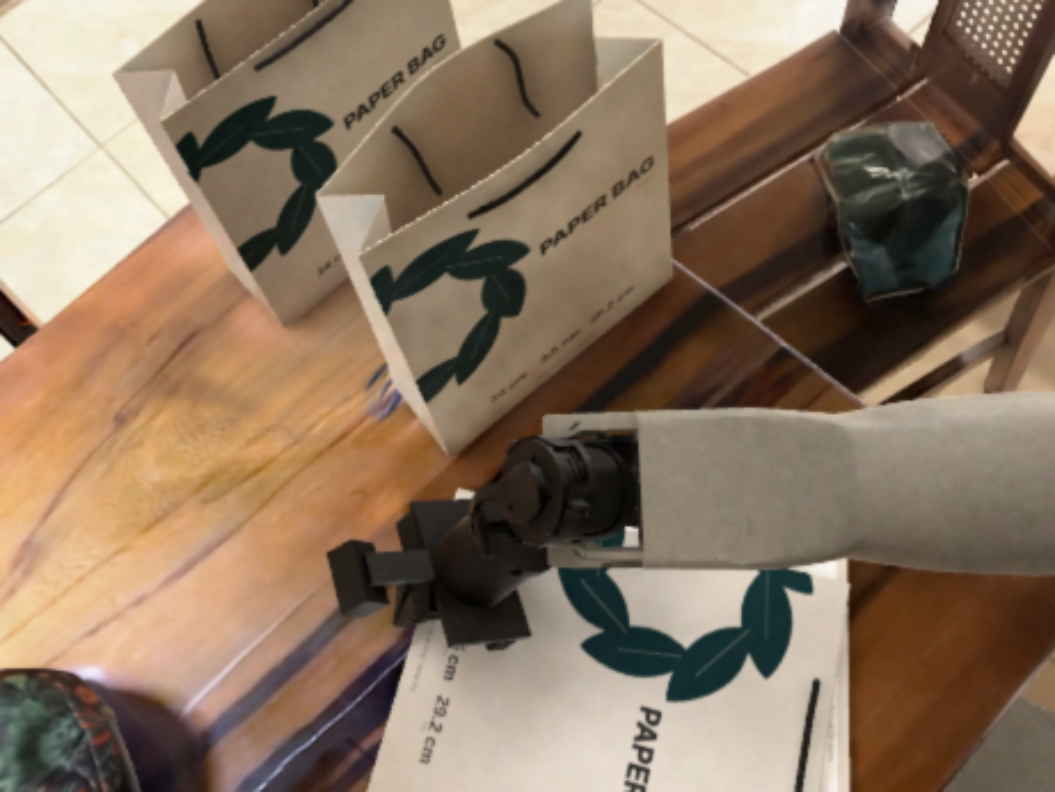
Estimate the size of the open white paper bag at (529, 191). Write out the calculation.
Physical span ≈ 26.9 cm
Endpoints: (368, 322), (663, 83)
Span in pixels = √((663 - 368)² + (322 - 83)²) = 380 px
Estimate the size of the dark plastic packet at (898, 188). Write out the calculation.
Physical span ≈ 19.3 cm
Endpoints: (881, 124), (925, 288)
Span in pixels = √((925 - 881)² + (288 - 124)²) = 170 px
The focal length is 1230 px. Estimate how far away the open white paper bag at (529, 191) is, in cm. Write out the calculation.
Depth = focal length × physical span / span in pixels = 1230 × 26.9 / 380 = 87.1 cm
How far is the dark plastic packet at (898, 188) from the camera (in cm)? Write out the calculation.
Depth = focal length × physical span / span in pixels = 1230 × 19.3 / 170 = 139.6 cm
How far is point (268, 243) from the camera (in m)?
0.978
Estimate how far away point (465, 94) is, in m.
0.839
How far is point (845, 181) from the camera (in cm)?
135.8
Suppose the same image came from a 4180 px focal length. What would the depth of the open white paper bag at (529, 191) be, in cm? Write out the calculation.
Depth = focal length × physical span / span in pixels = 4180 × 26.9 / 380 = 295.9 cm
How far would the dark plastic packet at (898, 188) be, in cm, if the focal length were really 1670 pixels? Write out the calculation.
Depth = focal length × physical span / span in pixels = 1670 × 19.3 / 170 = 189.6 cm
